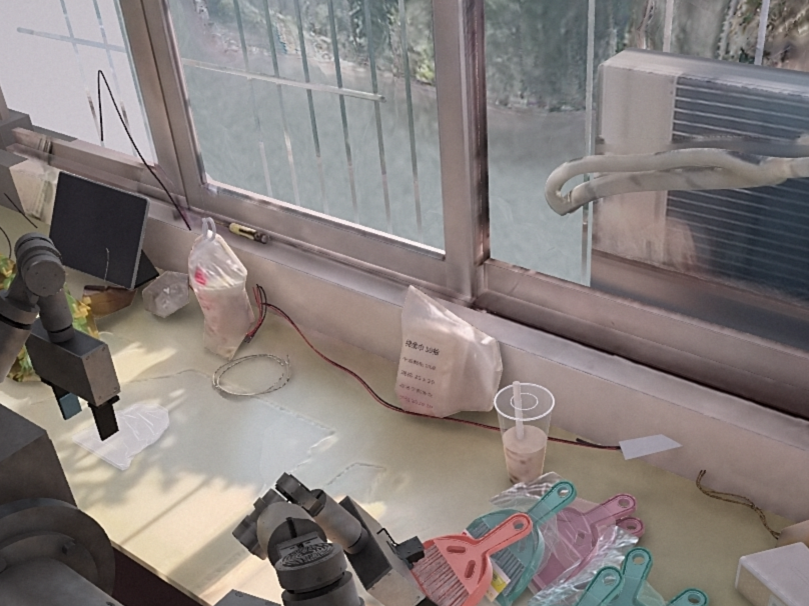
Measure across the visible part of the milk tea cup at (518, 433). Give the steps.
Real size ≈ 7.2 cm
Opposite edges: (501, 437), (548, 427)
Size in the image = √((548 − 501)² + (437 − 427)²) = 48 px
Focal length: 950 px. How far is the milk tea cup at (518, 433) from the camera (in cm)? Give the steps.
Distance = focal length × real size ÷ size in the image = 950 × 7.2 ÷ 48 = 142.5 cm
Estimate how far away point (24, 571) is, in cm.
66.7
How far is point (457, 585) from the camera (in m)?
1.327
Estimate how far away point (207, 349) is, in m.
1.887
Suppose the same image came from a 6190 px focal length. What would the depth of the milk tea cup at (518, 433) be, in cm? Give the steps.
Distance = focal length × real size ÷ size in the image = 6190 × 7.2 ÷ 48 = 928.5 cm
